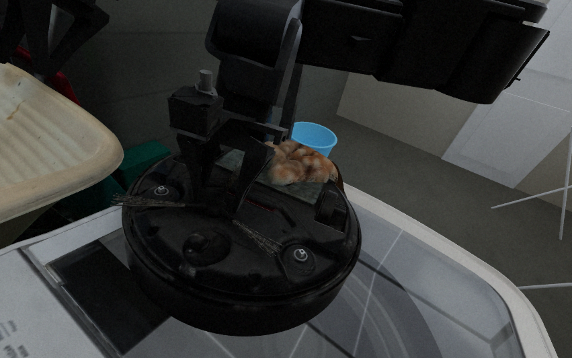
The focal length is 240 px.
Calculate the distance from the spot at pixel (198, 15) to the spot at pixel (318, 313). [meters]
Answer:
~1.223 meters
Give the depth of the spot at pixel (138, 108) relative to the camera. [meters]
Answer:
~1.006 meters
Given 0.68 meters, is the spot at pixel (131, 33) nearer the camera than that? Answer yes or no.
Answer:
no
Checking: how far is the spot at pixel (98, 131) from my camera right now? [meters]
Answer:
~0.401 meters
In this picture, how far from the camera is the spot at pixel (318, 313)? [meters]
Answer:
~0.263 meters
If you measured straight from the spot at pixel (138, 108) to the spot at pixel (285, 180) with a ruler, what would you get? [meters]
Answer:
~0.966 meters
